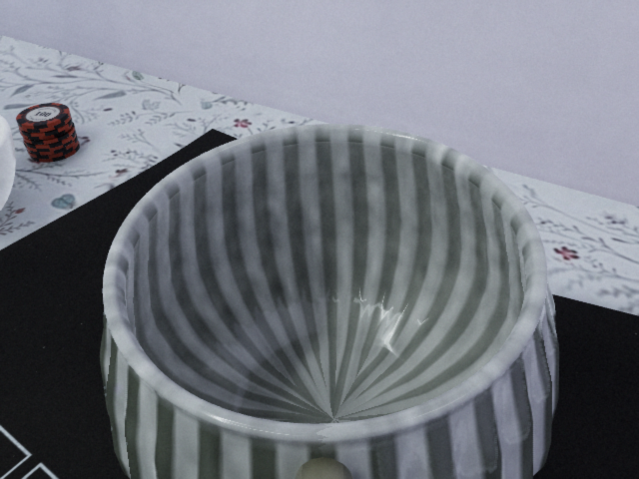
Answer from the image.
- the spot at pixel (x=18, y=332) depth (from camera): 12.4 inches.
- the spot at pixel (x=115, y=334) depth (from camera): 3.9 inches.
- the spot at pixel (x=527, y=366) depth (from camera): 3.9 inches.
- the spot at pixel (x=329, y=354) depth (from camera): 7.0 inches.
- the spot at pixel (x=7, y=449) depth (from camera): 10.3 inches.
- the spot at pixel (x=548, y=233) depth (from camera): 15.1 inches.
